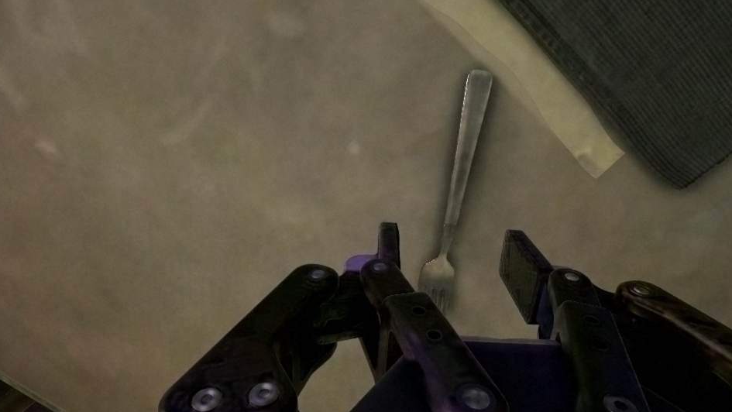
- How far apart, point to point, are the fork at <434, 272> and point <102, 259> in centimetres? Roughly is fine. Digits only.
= 25
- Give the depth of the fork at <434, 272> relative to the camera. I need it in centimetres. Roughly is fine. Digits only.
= 29
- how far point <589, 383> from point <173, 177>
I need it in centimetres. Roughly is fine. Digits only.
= 27
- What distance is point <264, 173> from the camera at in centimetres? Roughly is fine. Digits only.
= 27
